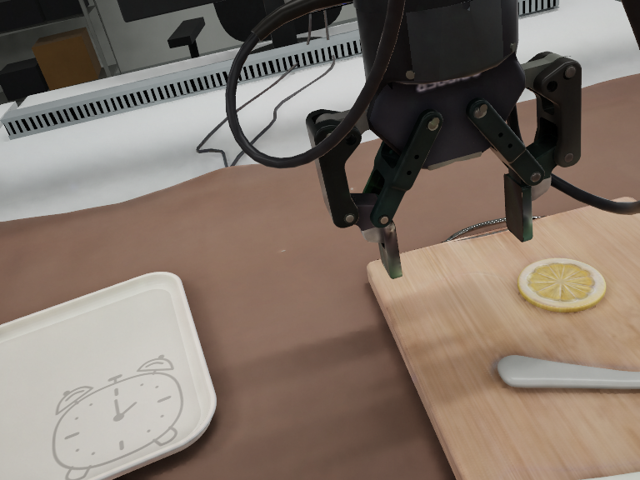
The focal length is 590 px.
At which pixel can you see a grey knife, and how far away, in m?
(519, 366), 0.369 m

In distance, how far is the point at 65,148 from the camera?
39.04 inches

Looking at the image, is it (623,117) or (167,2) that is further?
(167,2)

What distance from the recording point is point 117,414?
0.429 m

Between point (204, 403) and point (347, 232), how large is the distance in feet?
0.771

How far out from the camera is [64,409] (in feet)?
1.453

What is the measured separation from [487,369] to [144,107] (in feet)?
2.967

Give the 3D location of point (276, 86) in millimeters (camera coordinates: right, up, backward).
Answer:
(-80, 280, -1070)

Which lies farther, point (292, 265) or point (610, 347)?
point (292, 265)

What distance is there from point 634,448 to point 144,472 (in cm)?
29.6

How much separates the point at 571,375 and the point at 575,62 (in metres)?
0.184

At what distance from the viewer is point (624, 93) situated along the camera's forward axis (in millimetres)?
736

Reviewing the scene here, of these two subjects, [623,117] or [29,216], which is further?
[29,216]

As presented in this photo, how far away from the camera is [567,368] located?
36.1cm

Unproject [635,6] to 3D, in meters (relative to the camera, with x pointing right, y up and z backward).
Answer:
(0.078, 0.058, -0.146)

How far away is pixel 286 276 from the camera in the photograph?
1.785ft

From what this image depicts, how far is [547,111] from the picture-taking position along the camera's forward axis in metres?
0.322

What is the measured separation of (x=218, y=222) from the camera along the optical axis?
653 millimetres
